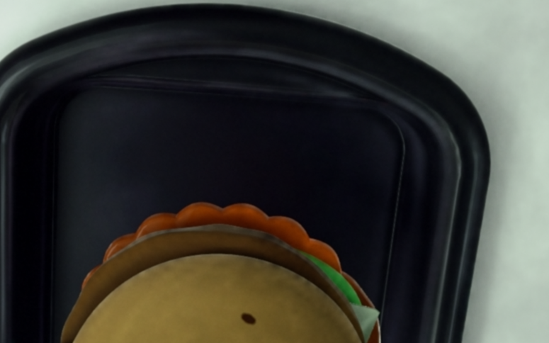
**How far back from the lens is the spot at pixel column 275, row 159? Round it.**
About 27 centimetres from the camera.

**Find the depth of the spot at pixel column 455, row 30. Round it.**
I'd estimate 26 centimetres.

**does the spot at pixel column 443, row 183 exceed 40 centimetres in distance from the camera
Return a boolean.**
False

**Is the spot at pixel column 191, row 231 or the spot at pixel column 417, row 171 the nearer one?**
It's the spot at pixel column 191, row 231.

**How far does the spot at pixel column 548, row 114 lie from the point of view of this shot? Round it.**
Close to 27 centimetres.

**From where this photo was taken, how far away is the spot at pixel column 448, row 2? Round it.**
26 centimetres, roughly.

**I need the actual distance from the spot at pixel column 417, row 171 to the spot at pixel column 448, row 2, not the on-screen one. Round it.**
Approximately 5 centimetres.

